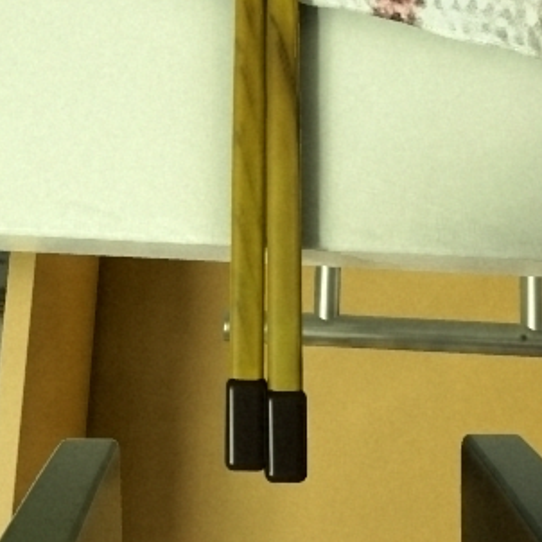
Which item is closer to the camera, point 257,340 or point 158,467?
point 257,340

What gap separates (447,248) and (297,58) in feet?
0.17

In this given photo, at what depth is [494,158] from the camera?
184 millimetres

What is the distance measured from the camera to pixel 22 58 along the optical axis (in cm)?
18.4

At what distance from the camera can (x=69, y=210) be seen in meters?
0.18

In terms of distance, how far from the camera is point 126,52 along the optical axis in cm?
18.4

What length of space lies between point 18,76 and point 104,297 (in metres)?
0.44

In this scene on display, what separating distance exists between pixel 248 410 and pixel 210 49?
0.252 ft

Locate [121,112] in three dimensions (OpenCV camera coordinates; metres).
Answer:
(-0.032, -0.034, 0.183)

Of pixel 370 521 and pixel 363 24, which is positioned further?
pixel 370 521

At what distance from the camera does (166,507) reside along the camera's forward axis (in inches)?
23.93

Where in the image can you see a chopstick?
(286,103)

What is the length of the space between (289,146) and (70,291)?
37.8cm

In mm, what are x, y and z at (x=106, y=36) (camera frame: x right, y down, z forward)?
(-36, -51, 184)

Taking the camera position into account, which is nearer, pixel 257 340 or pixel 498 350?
pixel 257 340

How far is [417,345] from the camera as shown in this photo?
31.6cm

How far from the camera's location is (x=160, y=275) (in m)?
0.62

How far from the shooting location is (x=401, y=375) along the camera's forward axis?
24.38 inches
